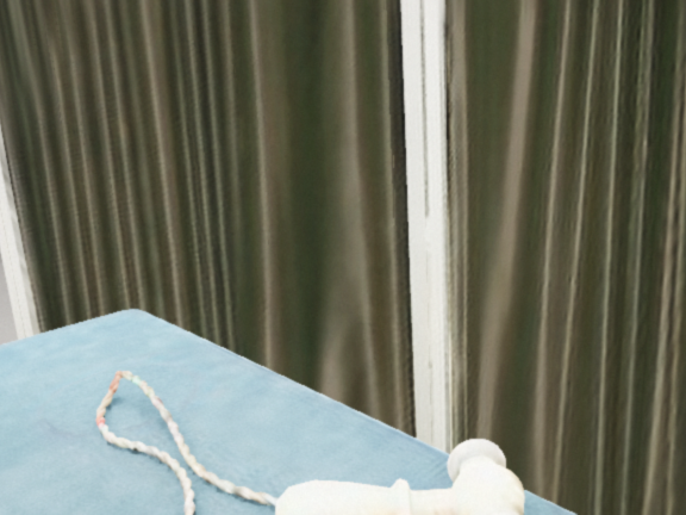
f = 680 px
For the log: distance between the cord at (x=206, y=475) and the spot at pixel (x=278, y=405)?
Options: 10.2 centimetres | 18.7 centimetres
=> 10.2 centimetres
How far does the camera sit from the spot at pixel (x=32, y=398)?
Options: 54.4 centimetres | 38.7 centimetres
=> 54.4 centimetres
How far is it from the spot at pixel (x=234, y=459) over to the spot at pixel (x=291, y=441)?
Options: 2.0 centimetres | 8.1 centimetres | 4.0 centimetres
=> 4.0 centimetres
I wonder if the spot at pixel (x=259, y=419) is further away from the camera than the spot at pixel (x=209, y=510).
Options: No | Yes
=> Yes
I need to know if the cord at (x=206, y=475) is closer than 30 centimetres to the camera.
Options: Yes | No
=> No
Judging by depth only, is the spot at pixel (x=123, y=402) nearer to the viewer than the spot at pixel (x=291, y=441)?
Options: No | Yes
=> No
